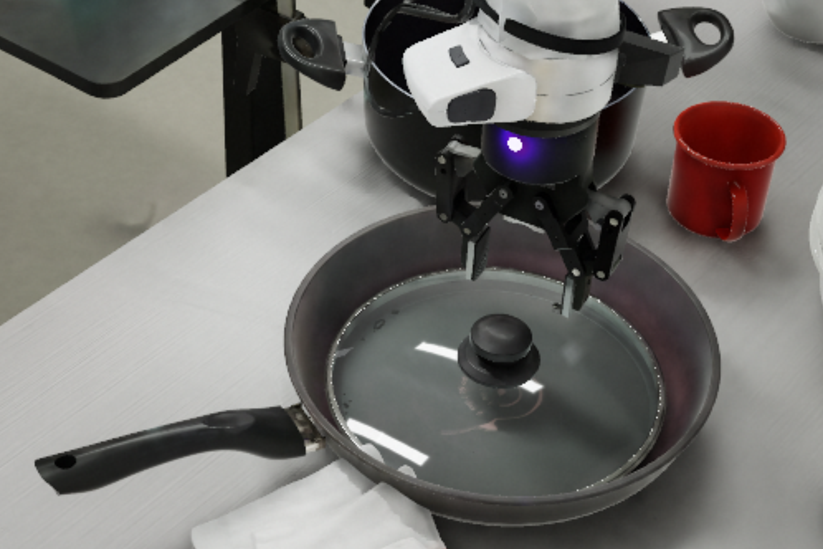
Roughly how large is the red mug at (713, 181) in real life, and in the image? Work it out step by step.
Actual size: about 11.6 cm
Edges: (697, 234), (740, 102)
Size in pixels = sqrt((740 - 697)^2 + (234 - 102)^2) = 139 px
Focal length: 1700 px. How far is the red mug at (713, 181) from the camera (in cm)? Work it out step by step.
Depth = focal length * actual size / size in pixels = 1700 * 11.6 / 139 = 141.9 cm
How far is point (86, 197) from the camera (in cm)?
287.5
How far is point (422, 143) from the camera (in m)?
1.376
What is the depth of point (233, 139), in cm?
172.4
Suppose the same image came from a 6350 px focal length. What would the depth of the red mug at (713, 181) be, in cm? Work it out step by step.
Depth = focal length * actual size / size in pixels = 6350 * 11.6 / 139 = 529.9 cm
